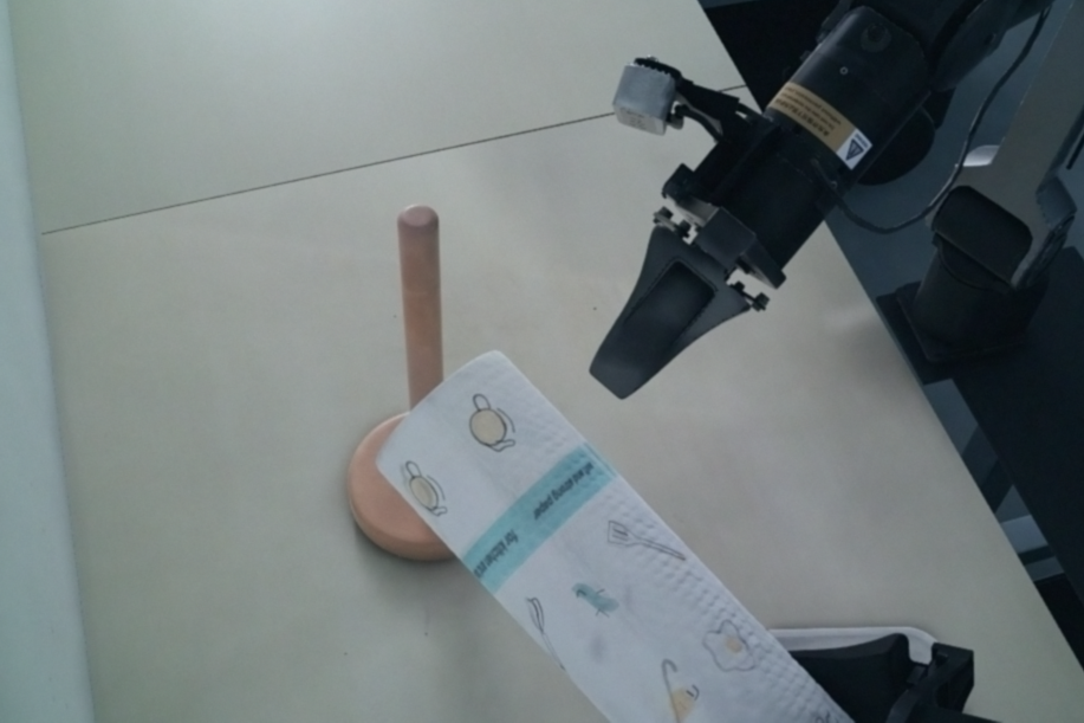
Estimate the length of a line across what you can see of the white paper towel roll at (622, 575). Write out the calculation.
Physical size: about 7.8 cm
Endpoints: (544, 650), (670, 530)
Size in the image = sqrt((670 - 544)^2 + (650 - 530)^2) = 174 px
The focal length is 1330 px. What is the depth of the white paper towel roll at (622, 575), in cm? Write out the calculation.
Depth = focal length * physical size / size in the image = 1330 * 7.8 / 174 = 59.6 cm
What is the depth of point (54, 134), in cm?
126.4
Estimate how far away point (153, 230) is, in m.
1.20
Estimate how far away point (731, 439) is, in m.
1.11
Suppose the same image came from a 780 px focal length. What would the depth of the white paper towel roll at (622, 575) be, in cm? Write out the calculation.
Depth = focal length * physical size / size in the image = 780 * 7.8 / 174 = 35.0 cm
